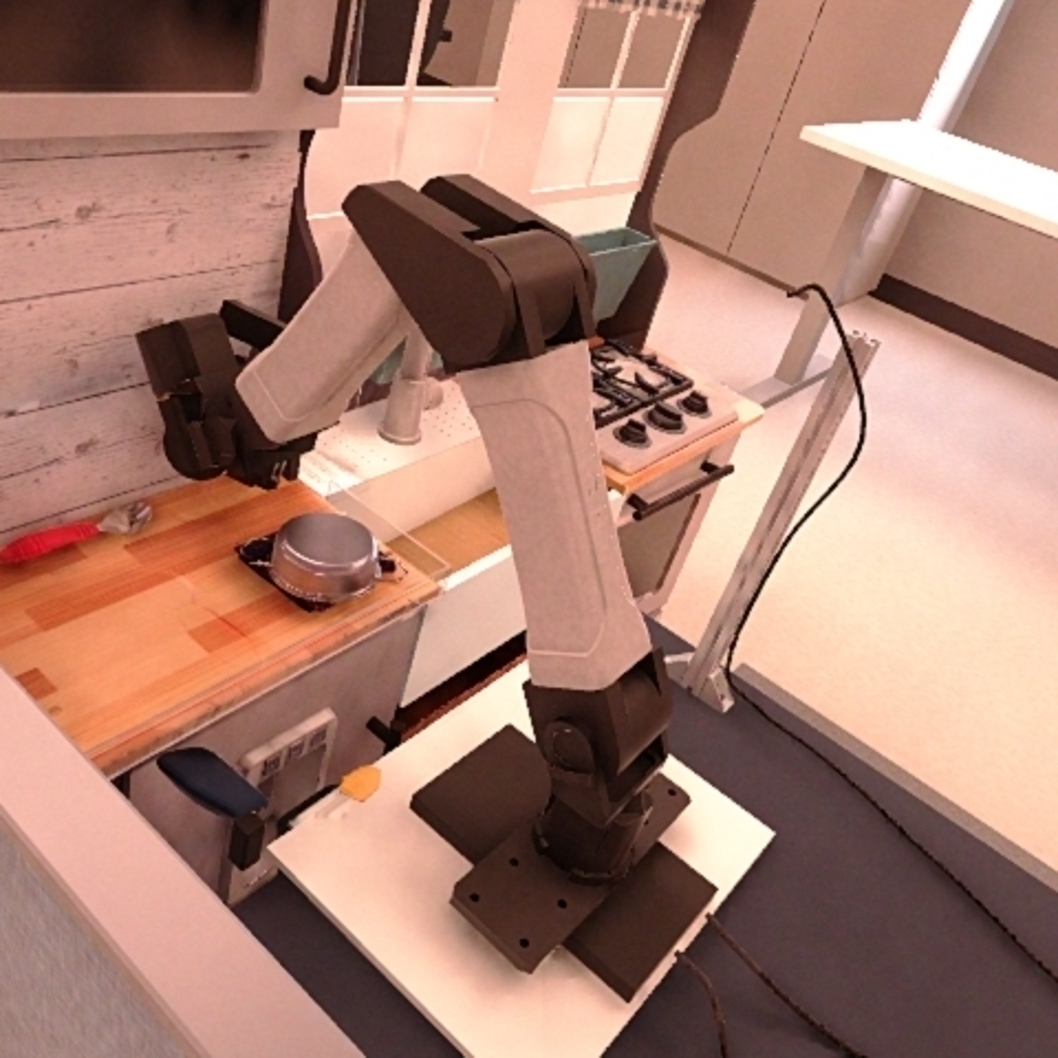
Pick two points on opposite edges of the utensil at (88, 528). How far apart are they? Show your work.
Actual size ≈ 12.9 cm
Edges: (0, 551), (151, 513)
Size in pixels = √((151 - 0)² + (551 - 513)²) = 156 px
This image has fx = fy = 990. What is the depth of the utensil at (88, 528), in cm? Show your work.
Distance = focal length · actual size / size in pixels = 990 · 12.9 / 156 = 81.9 cm
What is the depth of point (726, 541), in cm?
212.8
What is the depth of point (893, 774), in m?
1.639
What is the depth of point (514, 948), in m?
0.589
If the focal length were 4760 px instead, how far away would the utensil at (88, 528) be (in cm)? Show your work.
Distance = focal length · actual size / size in pixels = 4760 · 12.9 / 156 = 393.6 cm
